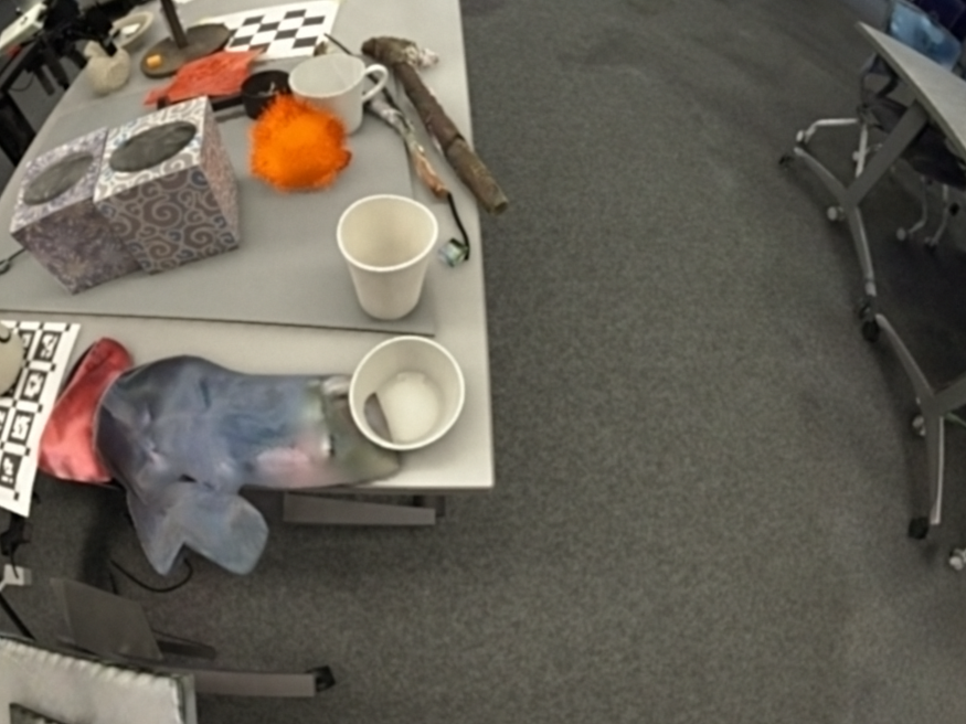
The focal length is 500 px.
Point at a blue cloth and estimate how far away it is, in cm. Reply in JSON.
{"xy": [173, 407], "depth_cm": 39.2}
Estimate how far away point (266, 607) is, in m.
1.025
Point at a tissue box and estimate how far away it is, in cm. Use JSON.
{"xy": [144, 173], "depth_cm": 36.5}
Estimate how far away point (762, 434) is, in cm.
118.6
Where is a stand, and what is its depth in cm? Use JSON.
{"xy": [190, 46], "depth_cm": 65.8}
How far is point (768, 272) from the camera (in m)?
1.398
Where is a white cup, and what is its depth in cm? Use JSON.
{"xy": [379, 256], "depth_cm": 45.3}
